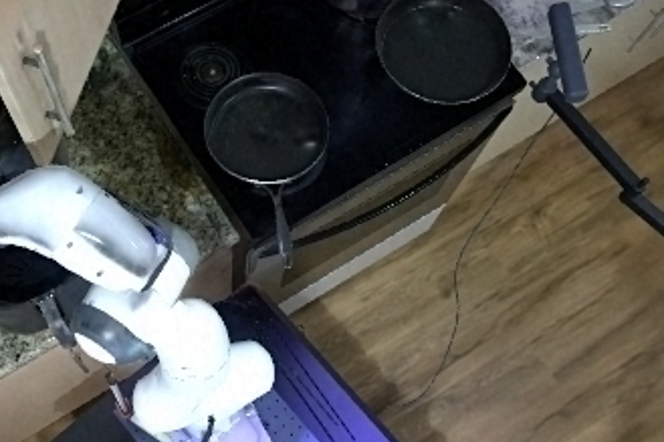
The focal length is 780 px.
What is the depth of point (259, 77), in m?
1.773
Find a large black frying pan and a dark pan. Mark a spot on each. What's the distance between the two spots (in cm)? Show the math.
Large black frying pan: pixel (243, 120), depth ≈ 177.1 cm
Dark pan: pixel (426, 41), depth ≈ 184.6 cm
Difference in the image plane ≈ 47.7 cm
Depth difference = 184.6 − 177.1 = 7.5 cm
Total distance = √(difference in the image plane² + depth difference²) = √(47.7² + 7.5²) = 48.3 cm
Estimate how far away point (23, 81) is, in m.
0.979
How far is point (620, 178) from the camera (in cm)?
133.3
